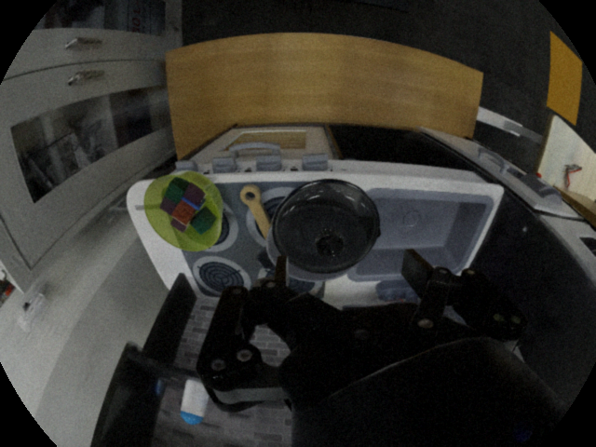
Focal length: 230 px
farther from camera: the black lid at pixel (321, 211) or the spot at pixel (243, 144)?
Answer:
The spot at pixel (243, 144).
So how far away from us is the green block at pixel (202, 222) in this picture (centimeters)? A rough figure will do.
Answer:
29cm.
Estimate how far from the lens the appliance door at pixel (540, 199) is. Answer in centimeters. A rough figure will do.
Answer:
23cm.
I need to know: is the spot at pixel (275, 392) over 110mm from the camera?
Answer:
No.
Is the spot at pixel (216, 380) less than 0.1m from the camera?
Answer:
Yes.
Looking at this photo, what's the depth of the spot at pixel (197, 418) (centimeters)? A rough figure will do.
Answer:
18cm.
